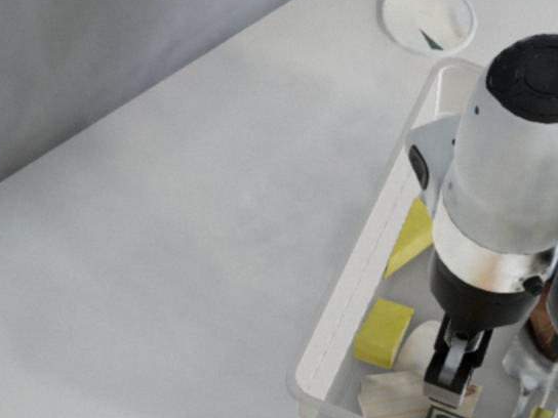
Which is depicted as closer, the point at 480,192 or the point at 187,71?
the point at 480,192

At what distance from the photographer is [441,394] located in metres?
1.62

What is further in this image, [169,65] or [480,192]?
[169,65]

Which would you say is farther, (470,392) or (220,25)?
(220,25)

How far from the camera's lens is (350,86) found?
1925mm

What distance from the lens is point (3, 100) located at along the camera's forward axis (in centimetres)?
174.8

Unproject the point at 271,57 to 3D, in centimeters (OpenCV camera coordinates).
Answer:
(-0.6, -12.1, 193.2)

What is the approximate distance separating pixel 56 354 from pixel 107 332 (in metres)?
0.04

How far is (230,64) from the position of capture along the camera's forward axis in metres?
1.92

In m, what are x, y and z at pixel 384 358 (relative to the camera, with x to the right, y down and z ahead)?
(0.077, 0.109, 1.762)

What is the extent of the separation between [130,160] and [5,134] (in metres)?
0.12

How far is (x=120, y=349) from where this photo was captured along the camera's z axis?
69.42 inches

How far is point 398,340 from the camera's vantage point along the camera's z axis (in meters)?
1.77

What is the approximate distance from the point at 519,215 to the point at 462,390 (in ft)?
0.57

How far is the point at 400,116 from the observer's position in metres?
1.91

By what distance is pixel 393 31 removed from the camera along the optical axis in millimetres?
1959

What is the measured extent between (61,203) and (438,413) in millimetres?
336

